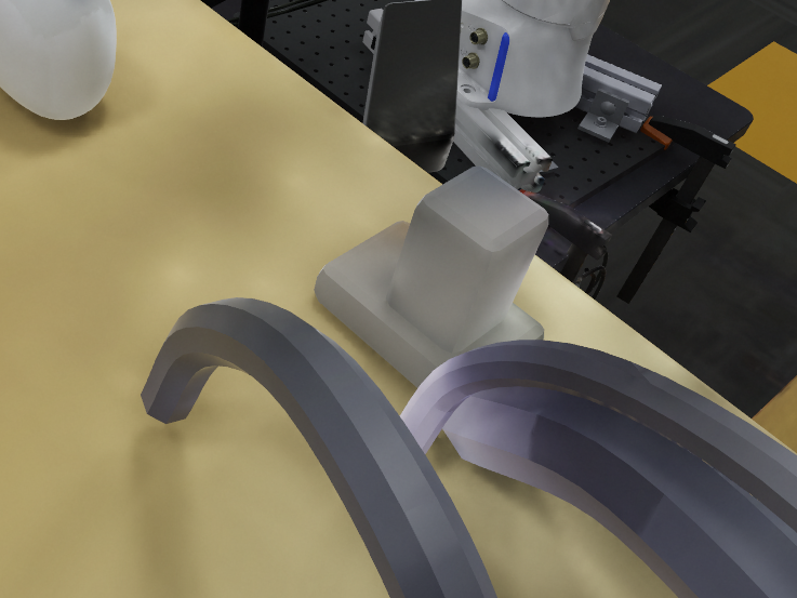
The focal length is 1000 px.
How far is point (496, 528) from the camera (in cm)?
13.0
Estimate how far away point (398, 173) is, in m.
0.176
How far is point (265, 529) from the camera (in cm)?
12.5
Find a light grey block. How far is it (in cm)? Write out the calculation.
Position in the image: (469, 292)
Edges: (369, 346), (548, 222)
Span in the image = sqrt((548 - 369)**2 + (346 - 222)**2) = 218 px
Physical span ~ 3.1 cm
Distance from the camera = focal length * physical span / span in the image = 1000 * 3.1 / 218 = 14.2 cm
